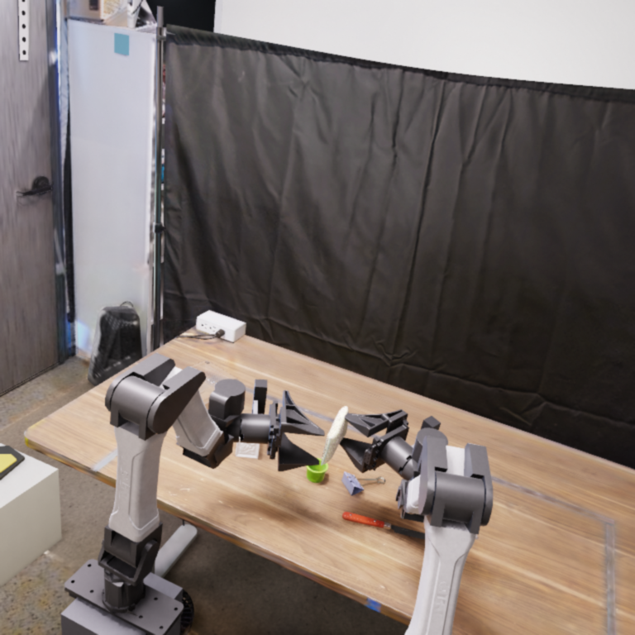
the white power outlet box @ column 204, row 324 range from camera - 1.92 m.
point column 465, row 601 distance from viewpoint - 1.15 m.
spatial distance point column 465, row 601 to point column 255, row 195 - 1.15 m.
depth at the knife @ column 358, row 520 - 1.28 m.
